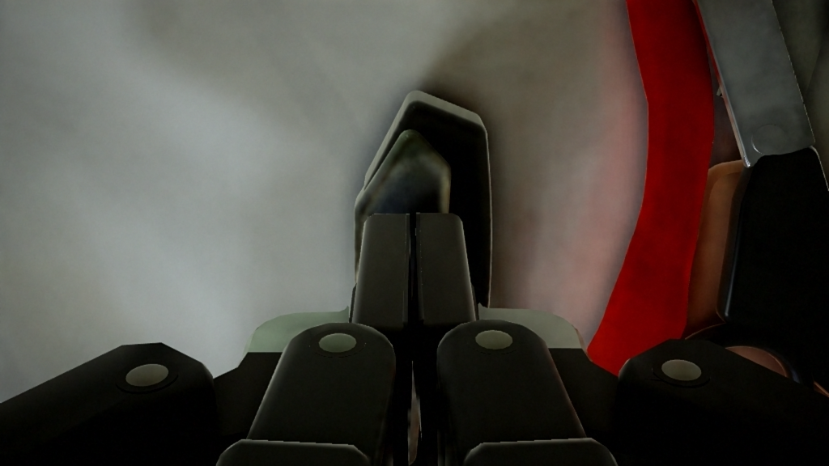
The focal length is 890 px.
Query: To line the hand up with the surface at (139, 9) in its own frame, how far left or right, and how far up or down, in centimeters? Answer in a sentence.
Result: To center the surface at (139, 9) on the tool axis, the gripper moves 4.7 cm left and 3.6 cm up.
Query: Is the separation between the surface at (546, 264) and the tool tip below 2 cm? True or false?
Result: False
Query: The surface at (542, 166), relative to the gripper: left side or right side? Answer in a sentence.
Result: Compared with the jaws, the surface at (542, 166) is off to the right.
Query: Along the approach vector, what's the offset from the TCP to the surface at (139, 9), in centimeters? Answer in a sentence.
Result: Counting only the direction the gripper points, the surface at (139, 9) is ahead of the jaw tips by 3.0 cm.
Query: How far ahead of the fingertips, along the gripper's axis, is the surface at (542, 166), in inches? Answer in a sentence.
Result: The axial distance from the jaws to the surface at (542, 166) is 1.1 in.
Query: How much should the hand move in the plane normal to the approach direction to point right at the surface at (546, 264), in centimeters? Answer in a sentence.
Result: To line the gripper up with the surface at (546, 264) in its own frame, it should move 2.5 cm right and 1.1 cm down.
